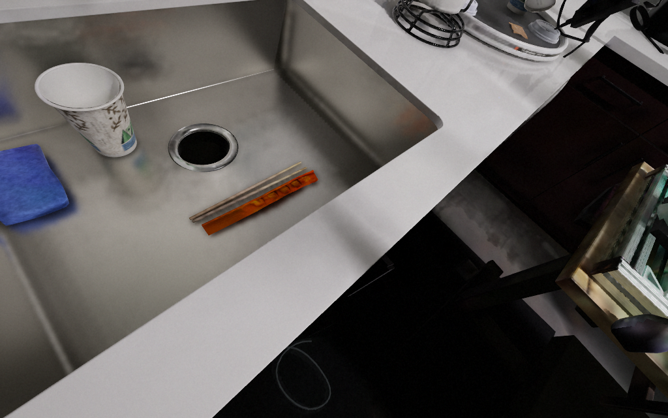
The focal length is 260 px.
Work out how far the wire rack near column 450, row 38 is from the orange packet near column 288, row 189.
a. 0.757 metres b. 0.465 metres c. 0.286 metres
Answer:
b
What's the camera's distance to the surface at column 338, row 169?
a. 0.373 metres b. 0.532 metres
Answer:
b
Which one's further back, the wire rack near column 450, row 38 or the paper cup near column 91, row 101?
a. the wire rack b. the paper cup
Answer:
a
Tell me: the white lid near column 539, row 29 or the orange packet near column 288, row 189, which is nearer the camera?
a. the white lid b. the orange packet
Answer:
b
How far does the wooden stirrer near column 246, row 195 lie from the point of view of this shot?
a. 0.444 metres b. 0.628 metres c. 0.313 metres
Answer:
a
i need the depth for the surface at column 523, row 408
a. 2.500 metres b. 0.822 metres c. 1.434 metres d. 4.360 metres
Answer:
b
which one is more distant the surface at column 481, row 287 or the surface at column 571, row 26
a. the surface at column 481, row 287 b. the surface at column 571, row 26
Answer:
a
